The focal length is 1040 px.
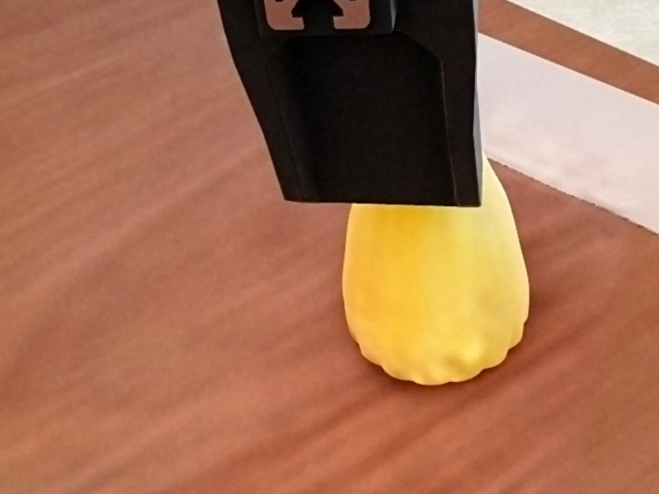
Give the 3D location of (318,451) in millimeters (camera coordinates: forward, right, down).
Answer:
(158, -2, 31)

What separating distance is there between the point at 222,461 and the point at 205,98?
0.355ft

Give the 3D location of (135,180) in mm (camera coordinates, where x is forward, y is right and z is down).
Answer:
(219, -40, -14)

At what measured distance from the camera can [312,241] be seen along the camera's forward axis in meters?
0.197

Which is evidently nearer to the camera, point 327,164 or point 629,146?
point 327,164

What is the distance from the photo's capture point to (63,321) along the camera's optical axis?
0.614 feet

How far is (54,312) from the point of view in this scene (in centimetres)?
19.0

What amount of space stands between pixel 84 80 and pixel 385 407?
132 mm

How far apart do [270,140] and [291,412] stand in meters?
0.061

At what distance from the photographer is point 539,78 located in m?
0.233

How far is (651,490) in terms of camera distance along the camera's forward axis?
0.145 metres

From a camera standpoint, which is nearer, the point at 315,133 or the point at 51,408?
the point at 315,133

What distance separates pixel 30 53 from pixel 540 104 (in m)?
0.131

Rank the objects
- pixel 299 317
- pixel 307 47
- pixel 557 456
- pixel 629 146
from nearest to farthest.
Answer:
pixel 307 47 → pixel 557 456 → pixel 299 317 → pixel 629 146

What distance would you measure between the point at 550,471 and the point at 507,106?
99 millimetres

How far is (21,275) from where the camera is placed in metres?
0.199

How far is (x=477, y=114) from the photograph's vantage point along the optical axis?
0.119 meters

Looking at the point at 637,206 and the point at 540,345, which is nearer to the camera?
the point at 540,345

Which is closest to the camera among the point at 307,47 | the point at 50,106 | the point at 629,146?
the point at 307,47

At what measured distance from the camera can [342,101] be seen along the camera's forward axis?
0.393 ft

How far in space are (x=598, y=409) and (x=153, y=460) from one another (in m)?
0.068

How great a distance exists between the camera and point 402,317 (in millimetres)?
158

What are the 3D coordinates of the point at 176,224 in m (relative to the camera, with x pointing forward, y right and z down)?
(0.206, -0.030, -0.004)
